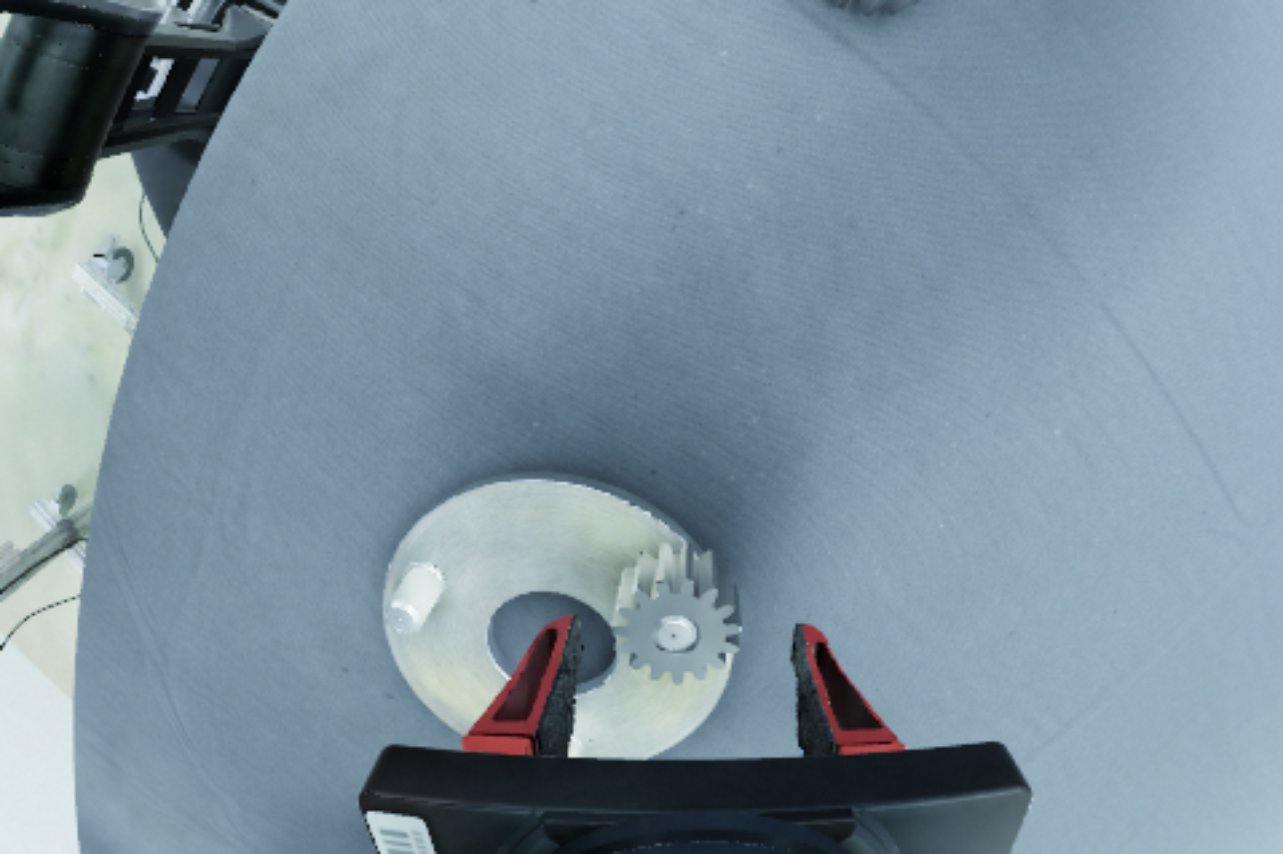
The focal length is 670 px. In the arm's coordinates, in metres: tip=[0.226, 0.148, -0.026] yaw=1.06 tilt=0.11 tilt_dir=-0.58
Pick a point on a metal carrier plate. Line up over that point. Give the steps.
Metal carrier plate: pixel (451, 571)
Where the gripper would land: (686, 584)
Error right in the image ≈ -0.086 m
Error up in the image ≈ -0.013 m
Image right, in the arm's axes = (cos(yaw), sin(yaw)) = (cos(1.06), sin(1.06)) = (0.489, 0.872)
Image up, in the arm's axes = (-sin(yaw), cos(yaw)) = (-0.872, 0.489)
Move = error right · image right + error up · image up = -0.086 · (0.489, 0.872) + (-0.013) · (-0.872, 0.489) = (-0.031, -0.081) m
Target = tip + move = (0.226, 0.148) + (-0.031, -0.081) = (0.195, 0.067) m
Length of the move = √((-0.031)² + (-0.081)²) = 0.087 m
Lined up to begin with (within 0.02 m)? 0.087 ≥ 0.02, so no
